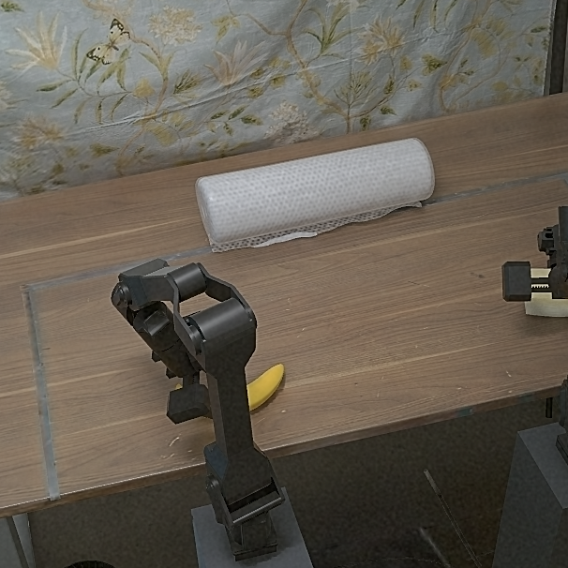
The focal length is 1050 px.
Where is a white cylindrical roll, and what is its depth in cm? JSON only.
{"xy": [238, 202], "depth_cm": 186.5}
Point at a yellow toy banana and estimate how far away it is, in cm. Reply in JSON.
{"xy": [263, 384], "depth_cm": 162.3}
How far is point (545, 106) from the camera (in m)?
2.183
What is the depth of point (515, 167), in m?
2.037
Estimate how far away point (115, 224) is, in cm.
200.3
